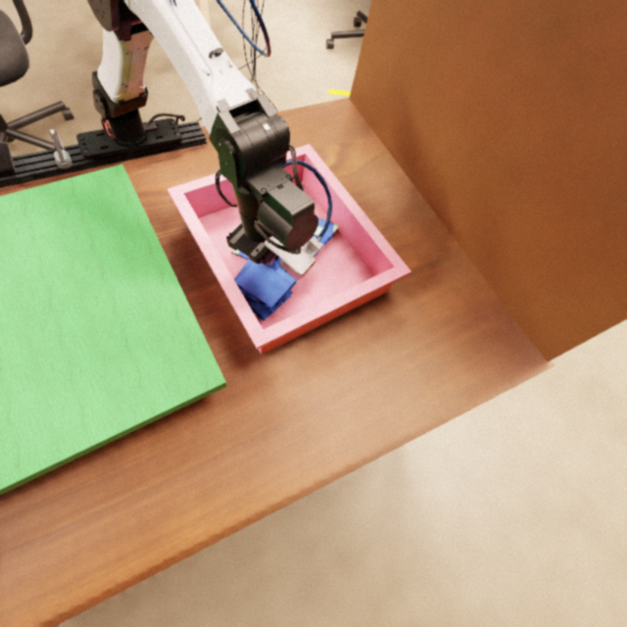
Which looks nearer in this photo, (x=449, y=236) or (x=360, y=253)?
(x=360, y=253)

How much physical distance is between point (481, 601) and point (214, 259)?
4.180 ft

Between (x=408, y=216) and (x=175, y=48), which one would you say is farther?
(x=408, y=216)

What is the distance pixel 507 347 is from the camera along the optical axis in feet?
2.37

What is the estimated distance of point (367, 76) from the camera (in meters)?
0.91

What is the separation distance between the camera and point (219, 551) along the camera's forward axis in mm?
1146

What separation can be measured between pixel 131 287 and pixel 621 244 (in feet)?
2.34

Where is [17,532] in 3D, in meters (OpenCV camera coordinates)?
(-0.389, 0.287, 0.508)

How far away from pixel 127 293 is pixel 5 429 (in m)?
0.23

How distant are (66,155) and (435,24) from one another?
742 millimetres

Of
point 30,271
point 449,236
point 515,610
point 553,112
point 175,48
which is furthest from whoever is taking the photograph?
point 515,610

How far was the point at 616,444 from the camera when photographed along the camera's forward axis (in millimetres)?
1437

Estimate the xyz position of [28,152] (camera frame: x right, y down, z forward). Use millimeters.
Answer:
(-1298, -735, 1768)

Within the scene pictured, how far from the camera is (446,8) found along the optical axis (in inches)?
25.80

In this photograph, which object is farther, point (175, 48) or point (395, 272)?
point (395, 272)

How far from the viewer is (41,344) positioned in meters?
0.55

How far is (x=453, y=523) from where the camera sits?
125.1 cm

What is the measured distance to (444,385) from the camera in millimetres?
671

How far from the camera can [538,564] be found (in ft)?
4.01

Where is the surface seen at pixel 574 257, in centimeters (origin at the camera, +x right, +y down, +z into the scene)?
(40.3, -8.7, 59.8)

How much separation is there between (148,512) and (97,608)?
82.3 centimetres

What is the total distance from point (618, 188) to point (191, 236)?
686mm

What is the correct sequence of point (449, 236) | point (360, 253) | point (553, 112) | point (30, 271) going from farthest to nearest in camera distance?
1. point (449, 236)
2. point (360, 253)
3. point (30, 271)
4. point (553, 112)
